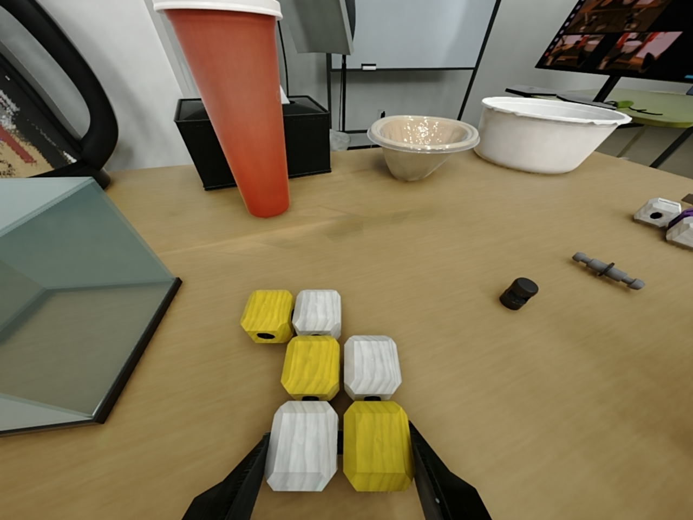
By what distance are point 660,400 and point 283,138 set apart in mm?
362

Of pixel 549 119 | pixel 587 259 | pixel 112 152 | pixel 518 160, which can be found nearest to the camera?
pixel 587 259

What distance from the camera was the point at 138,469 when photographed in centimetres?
10.7

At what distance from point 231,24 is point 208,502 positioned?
0.258 metres

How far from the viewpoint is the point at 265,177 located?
23.0cm

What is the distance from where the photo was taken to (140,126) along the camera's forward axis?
33.8 centimetres

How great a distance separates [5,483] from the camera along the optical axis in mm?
102

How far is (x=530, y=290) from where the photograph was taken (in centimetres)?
16.5

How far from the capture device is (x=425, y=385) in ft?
0.452

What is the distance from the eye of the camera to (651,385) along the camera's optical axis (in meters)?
0.142

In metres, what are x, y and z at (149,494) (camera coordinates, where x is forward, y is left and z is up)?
(0.101, 0.094, -0.112)

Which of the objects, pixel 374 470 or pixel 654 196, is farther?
pixel 654 196

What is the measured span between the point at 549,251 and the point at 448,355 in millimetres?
196

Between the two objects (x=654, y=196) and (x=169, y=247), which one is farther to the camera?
(x=654, y=196)

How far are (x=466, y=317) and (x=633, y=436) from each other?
10.1 centimetres

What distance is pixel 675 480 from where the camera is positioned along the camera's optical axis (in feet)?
0.360

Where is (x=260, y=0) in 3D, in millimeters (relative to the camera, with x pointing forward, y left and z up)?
(148, 60, 182)
